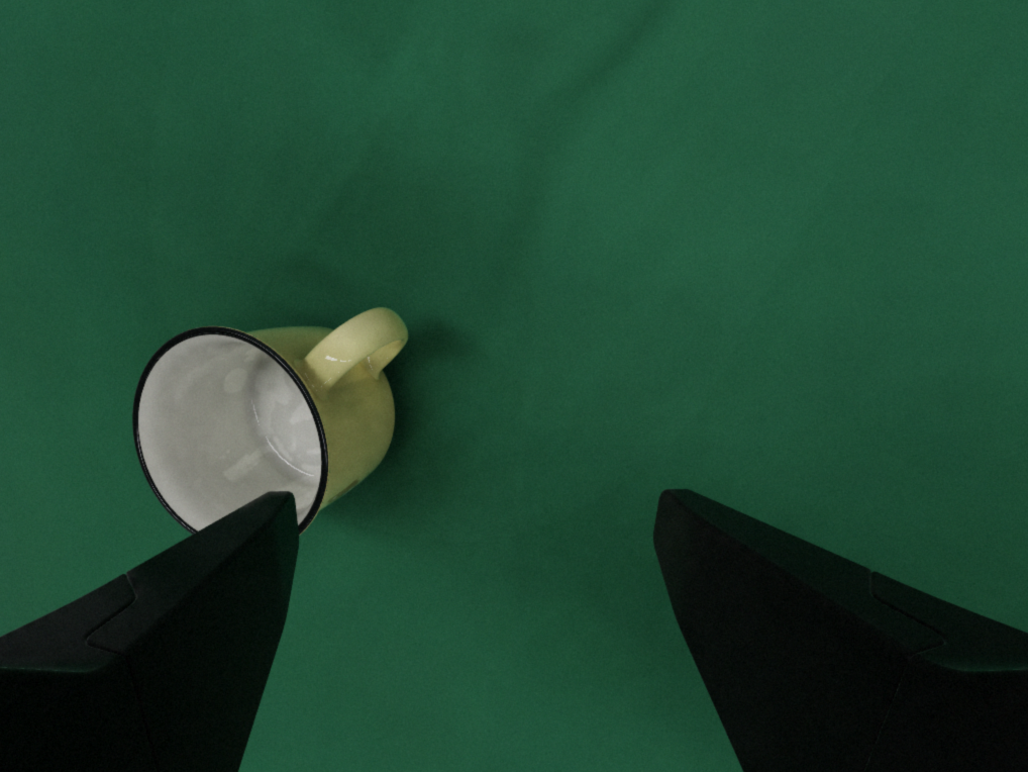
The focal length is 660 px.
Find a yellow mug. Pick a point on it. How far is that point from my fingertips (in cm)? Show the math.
Where the fingertips would meet: at (475, 520), depth ≈ 11.1 cm
Yellow mug: at (233, 442), depth ≈ 33.8 cm
Ahead = object depth − fingertip depth = 33.8 − 11.1 = 22.7 cm
Right of the fingertips ≈ -10.5 cm
Down from the fingertips ≈ -2.3 cm
Distance = √(ahead² + right² + down²) = √(22.7² + (-10.5)² + (-2.3)²) = 25.1 cm
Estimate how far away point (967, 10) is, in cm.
22.0
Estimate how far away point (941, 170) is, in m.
0.23
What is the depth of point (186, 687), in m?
0.07
